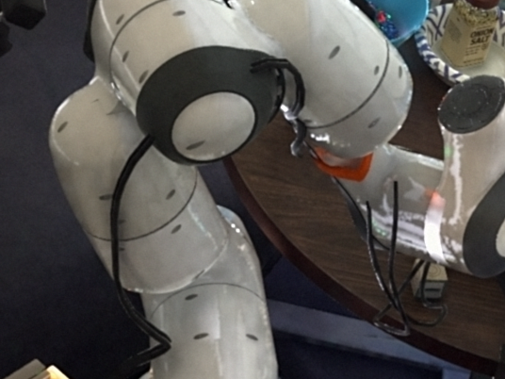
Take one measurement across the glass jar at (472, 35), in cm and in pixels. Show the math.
Real span ≈ 5.5 cm
Opposite edges: (445, 26), (490, 41)
Span in pixels = √((490 - 445)² + (41 - 26)²) = 47 px
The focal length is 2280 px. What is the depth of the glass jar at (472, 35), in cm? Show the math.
Distance = focal length · real span / span in pixels = 2280 · 5.5 / 47 = 266.8 cm
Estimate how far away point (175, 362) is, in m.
2.002
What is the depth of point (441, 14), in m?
2.651
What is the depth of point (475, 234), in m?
2.085
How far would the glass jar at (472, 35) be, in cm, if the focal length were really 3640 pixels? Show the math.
Distance = focal length · real span / span in pixels = 3640 · 5.5 / 47 = 426.0 cm
